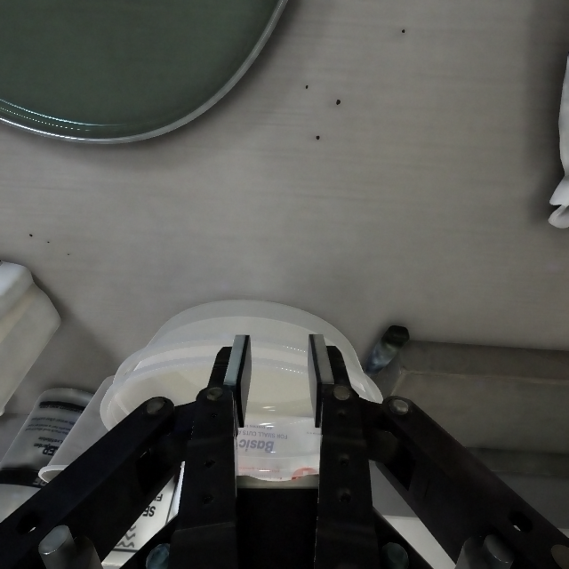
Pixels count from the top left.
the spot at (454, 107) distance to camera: 17.4 cm
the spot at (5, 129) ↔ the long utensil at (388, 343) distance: 32.2 cm
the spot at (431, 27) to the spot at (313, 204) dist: 10.7 cm
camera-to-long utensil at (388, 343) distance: 30.5 cm
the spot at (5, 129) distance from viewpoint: 19.6 cm
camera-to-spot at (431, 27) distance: 15.1 cm
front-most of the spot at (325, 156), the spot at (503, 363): The spot at (325, 156)
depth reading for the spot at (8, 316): 26.7 cm
